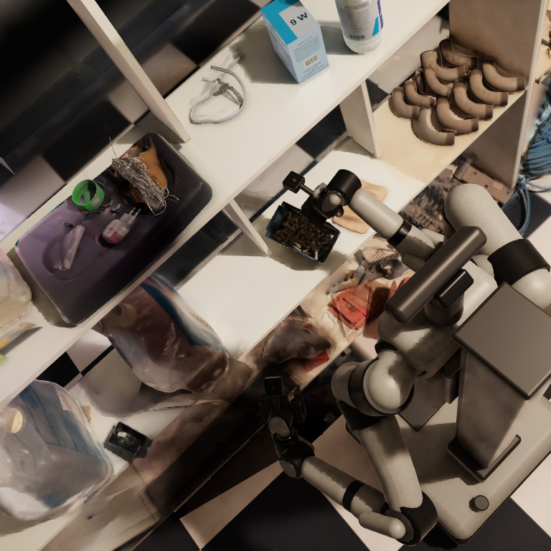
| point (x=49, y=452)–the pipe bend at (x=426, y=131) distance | 4 ft |
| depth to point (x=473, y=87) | 5 ft |
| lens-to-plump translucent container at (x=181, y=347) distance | 4 ft |
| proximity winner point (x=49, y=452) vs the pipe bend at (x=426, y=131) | point (x=49, y=452) |
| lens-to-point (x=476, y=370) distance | 3 ft |
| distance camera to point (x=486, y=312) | 3 ft |
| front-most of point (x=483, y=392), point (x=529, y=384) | point (x=529, y=384) |
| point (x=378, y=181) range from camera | 5 ft |
